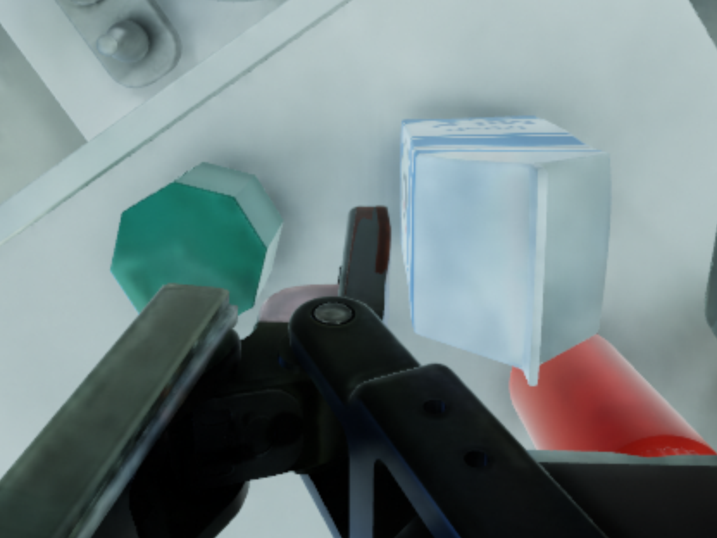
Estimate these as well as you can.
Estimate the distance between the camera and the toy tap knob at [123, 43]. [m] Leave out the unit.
0.568
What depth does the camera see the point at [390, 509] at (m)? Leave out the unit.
0.103
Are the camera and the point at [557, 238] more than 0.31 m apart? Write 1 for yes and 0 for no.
0
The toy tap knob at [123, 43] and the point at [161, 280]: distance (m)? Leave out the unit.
0.386
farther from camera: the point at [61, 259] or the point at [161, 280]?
point at [61, 259]
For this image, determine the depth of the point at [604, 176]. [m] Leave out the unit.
0.176
